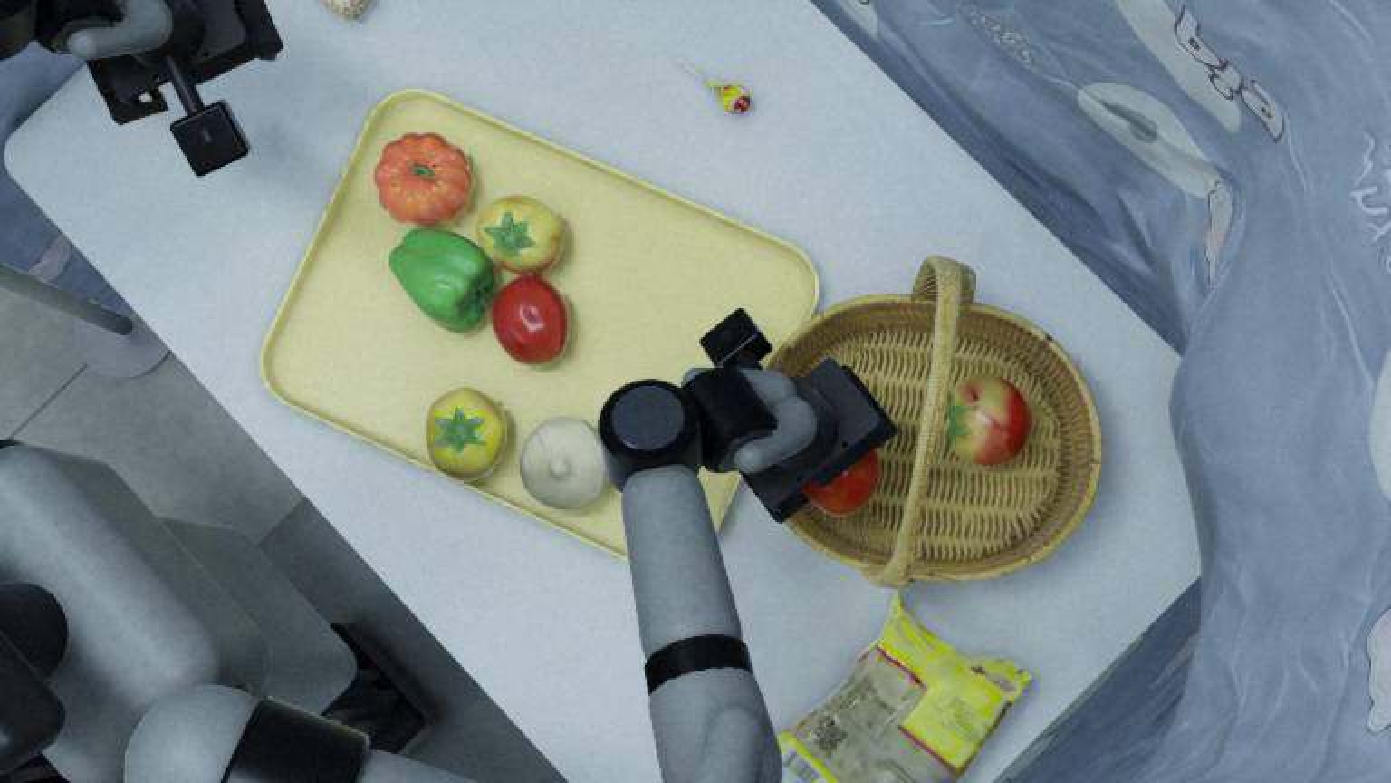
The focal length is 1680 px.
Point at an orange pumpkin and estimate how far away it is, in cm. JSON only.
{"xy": [404, 187], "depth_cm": 141.1}
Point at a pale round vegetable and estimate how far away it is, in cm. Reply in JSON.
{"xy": [576, 479], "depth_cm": 136.1}
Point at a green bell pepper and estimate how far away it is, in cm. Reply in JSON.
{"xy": [453, 299], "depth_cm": 139.5}
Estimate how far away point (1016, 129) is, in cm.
139.0
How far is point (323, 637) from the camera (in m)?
1.296
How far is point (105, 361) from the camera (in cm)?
223.6
